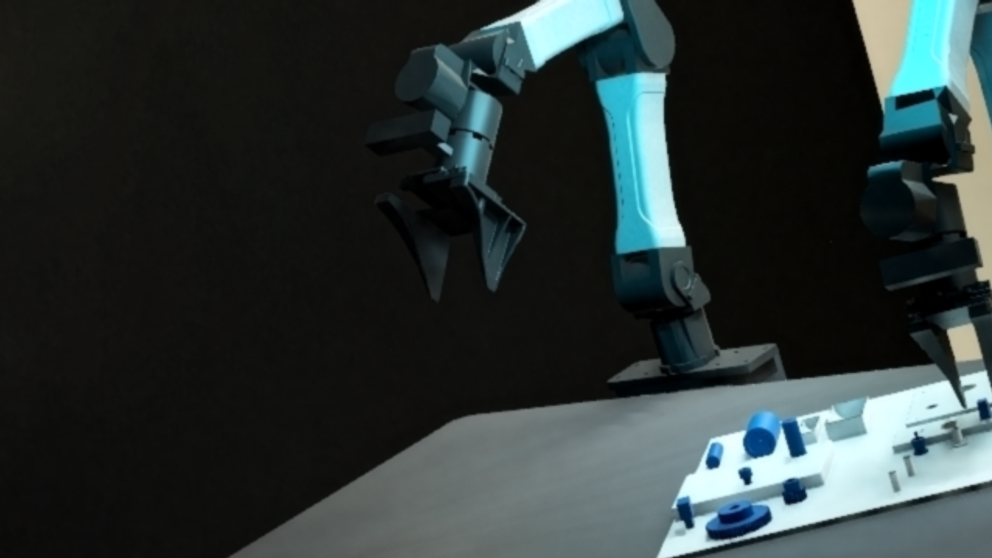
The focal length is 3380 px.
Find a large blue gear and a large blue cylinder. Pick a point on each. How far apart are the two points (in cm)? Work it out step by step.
Large blue gear: pixel (740, 512), depth ≈ 314.4 cm
Large blue cylinder: pixel (757, 428), depth ≈ 335.9 cm
Gap across the image ≈ 8.4 cm
Depth gap = 335.9 - 314.4 = 21.5 cm
Straight-line distance = √(gap across the image² + depth gap²) = √(8.4² + 21.5²) = 23.1 cm
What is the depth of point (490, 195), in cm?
343.9
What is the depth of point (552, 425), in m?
3.798
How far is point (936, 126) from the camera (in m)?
3.185
